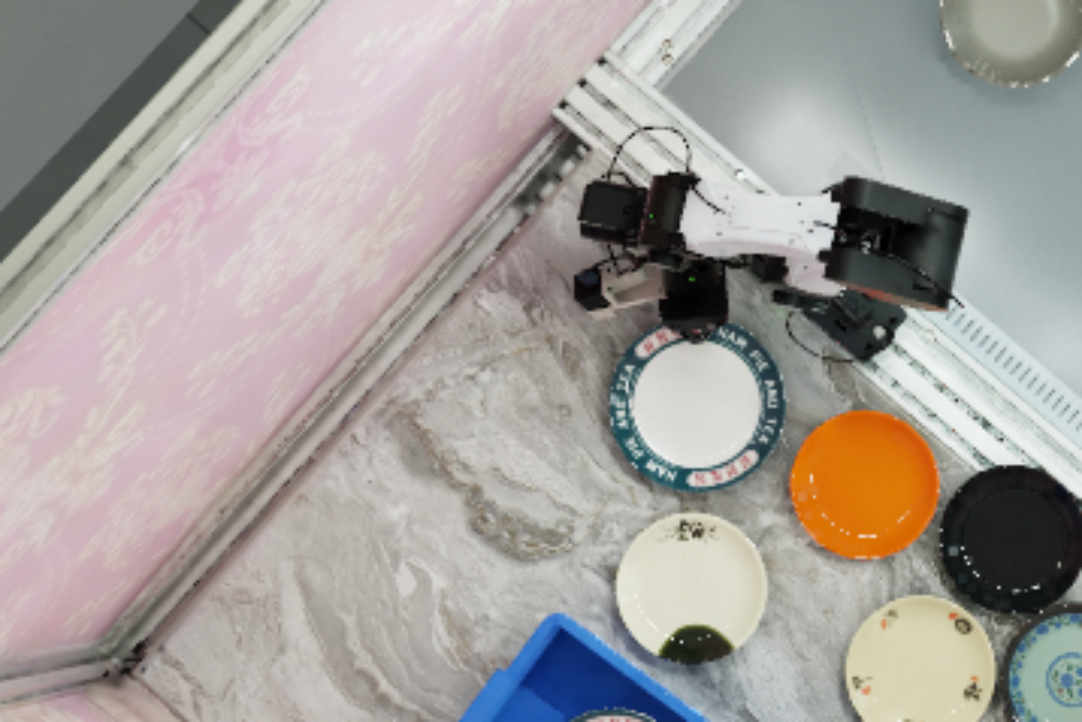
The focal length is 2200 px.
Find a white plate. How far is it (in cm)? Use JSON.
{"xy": [660, 391], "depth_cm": 223.9}
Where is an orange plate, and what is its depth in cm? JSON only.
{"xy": [868, 463], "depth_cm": 224.8}
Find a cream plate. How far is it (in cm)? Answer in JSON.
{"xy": [675, 575], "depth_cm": 222.4}
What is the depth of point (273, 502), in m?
2.259
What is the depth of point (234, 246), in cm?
165.2
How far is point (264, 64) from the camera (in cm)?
126.9
